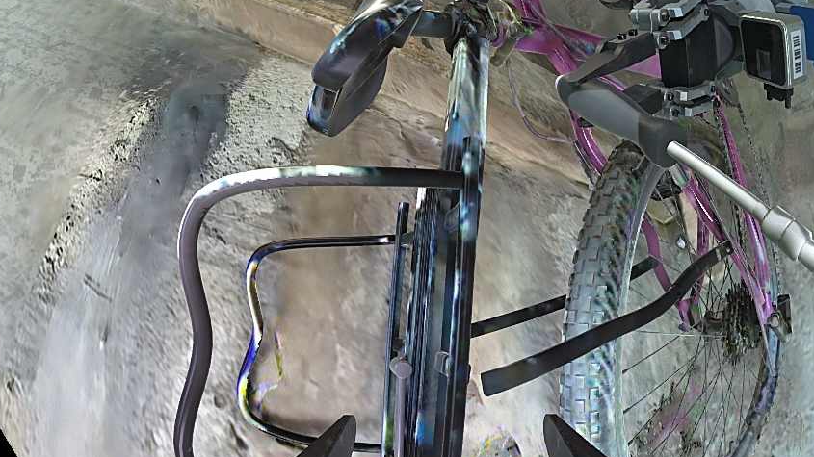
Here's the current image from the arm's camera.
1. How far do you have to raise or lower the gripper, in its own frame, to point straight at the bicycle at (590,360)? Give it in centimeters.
It's 9.4 cm down in the gripper's frame.
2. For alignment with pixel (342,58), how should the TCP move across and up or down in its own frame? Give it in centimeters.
Move 6.5 cm left and 12.9 cm up.
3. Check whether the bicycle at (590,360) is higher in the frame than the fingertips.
Yes.
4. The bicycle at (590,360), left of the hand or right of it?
My answer: right.
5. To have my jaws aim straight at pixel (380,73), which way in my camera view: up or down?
Up, in the image.
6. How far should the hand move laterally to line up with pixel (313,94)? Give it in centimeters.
About 10.5 cm left, I think.
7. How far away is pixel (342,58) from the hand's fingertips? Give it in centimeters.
The gap is 20.0 cm.
